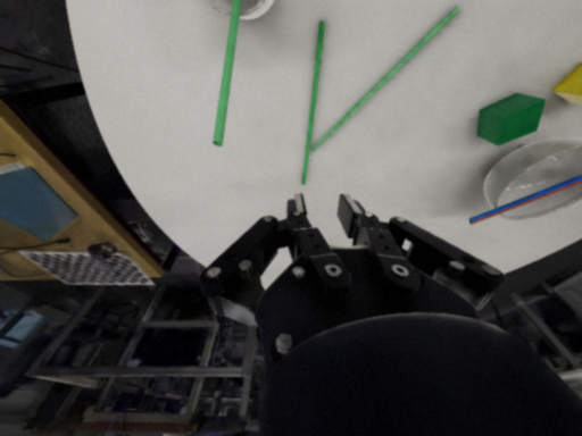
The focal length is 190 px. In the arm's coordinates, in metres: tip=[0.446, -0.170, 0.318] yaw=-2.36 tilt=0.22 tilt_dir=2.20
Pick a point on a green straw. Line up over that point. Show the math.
Green straw: pixel (313, 105)
Spot straight below the gripper: (307, 125)
Offset right in the picture ≈ 0.006 m
Offset up in the picture ≈ 0.035 m
Picture right, in the arm's axes = (cos(yaw), sin(yaw)) = (cos(-2.36), sin(-2.36)) = (-0.710, -0.704)
Picture up, in the arm's axes = (-sin(yaw), cos(yaw)) = (0.704, -0.710)
Move = offset right × picture right + offset up × picture up = 0.006 × (-0.710, -0.704) + 0.035 × (0.704, -0.710) = (0.020, -0.029) m
Goal = tip + move = (0.446, -0.170) + (0.020, -0.029) = (0.466, -0.199) m
Distance to move = √(0.020² + (-0.029)²) = 0.035 m
Already lined up (within 0.02 m)? 0.035 ≥ 0.02, so no
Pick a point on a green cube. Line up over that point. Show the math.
Green cube: pixel (507, 117)
Spot straight below the gripper: (307, 125)
Offset right in the picture ≈ 0.293 m
Offset up in the picture ≈ 0.035 m
Picture right, in the arm's axes = (cos(yaw), sin(yaw)) = (cos(-2.36), sin(-2.36)) = (-0.710, -0.704)
Picture up, in the arm's axes = (-sin(yaw), cos(yaw)) = (0.704, -0.710)
Move = offset right × picture right + offset up × picture up = 0.293 × (-0.710, -0.704) + 0.035 × (0.704, -0.710) = (-0.183, -0.231) m
Goal = tip + move = (0.446, -0.170) + (-0.183, -0.231) = (0.263, -0.401) m
Distance to move = √((-0.183)² + (-0.231)²) = 0.295 m
Already lined up (within 0.02 m)? 0.295 ≥ 0.02, so no
